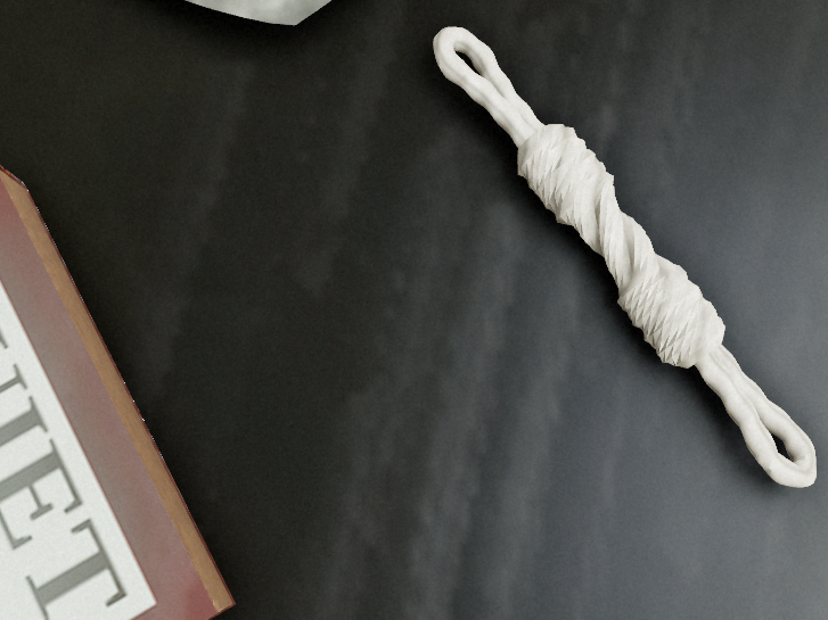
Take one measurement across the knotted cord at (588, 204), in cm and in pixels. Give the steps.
Real size ≈ 12.2 cm
Opposite edges: (452, 27), (804, 486)
Apparent size = √((804 - 452)² + (486 - 27)²) = 578 px
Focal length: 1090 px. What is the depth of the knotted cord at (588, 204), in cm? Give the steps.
Distance from the camera = focal length × real size / apparent size = 1090 × 12.2 / 578 = 23.0 cm
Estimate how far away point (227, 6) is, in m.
0.240
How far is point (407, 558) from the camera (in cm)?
22.6
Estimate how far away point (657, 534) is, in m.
0.226
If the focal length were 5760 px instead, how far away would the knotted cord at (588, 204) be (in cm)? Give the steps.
Distance from the camera = focal length × real size / apparent size = 5760 × 12.2 / 578 = 121.6 cm
